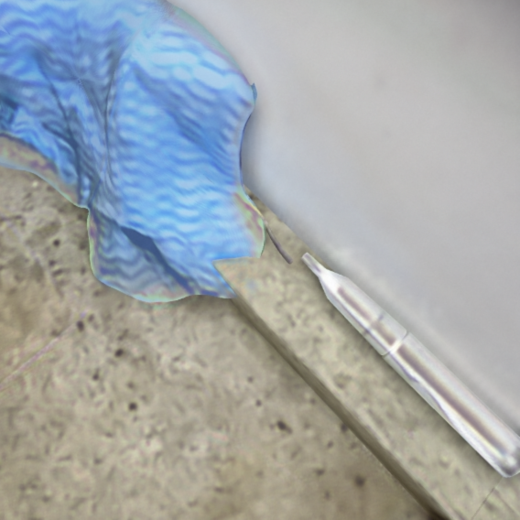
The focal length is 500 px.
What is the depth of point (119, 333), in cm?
22.4
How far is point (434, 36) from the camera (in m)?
0.109
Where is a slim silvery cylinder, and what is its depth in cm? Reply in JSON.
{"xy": [494, 440], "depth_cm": 18.3}
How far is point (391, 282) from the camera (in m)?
0.189
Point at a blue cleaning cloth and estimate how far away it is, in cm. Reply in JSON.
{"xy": [102, 104], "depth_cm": 20.6}
